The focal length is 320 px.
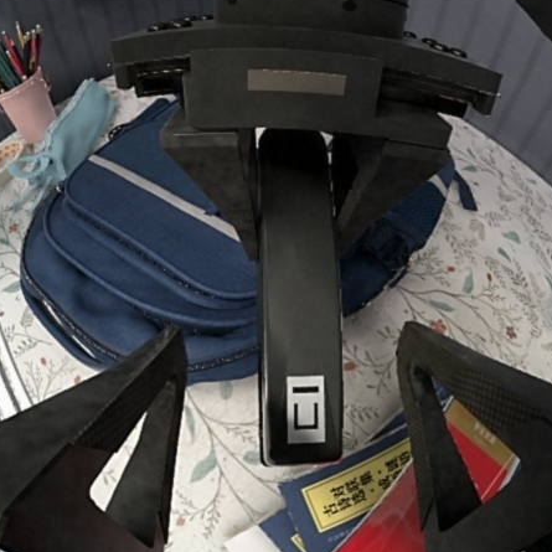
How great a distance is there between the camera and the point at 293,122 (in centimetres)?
7.1

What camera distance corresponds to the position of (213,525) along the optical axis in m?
0.181

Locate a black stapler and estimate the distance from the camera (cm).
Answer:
(309,392), 9.2 cm

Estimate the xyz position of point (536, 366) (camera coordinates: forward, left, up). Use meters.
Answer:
(0.245, -0.265, -0.090)

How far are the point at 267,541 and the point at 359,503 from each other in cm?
6.7

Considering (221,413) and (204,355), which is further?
(221,413)

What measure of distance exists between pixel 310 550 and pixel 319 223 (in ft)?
0.620

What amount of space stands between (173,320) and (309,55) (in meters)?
0.174

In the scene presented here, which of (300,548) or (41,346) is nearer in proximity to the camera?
(300,548)

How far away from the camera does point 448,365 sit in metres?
0.068

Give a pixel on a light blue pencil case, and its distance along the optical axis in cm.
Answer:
(56,159), 31.2 cm

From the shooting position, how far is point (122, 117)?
1.364 feet

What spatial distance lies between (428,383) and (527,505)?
0.053 m

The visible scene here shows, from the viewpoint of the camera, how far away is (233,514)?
18.7 centimetres

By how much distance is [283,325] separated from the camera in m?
0.100

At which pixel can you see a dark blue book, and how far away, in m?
[342,495], 0.166 m

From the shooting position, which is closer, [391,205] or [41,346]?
[391,205]

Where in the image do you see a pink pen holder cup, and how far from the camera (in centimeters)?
(22, 99), 32.2 centimeters

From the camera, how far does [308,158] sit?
0.414 ft

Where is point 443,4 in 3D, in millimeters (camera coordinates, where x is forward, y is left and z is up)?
(355, -286, 454)

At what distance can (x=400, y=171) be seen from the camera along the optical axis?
0.274 feet
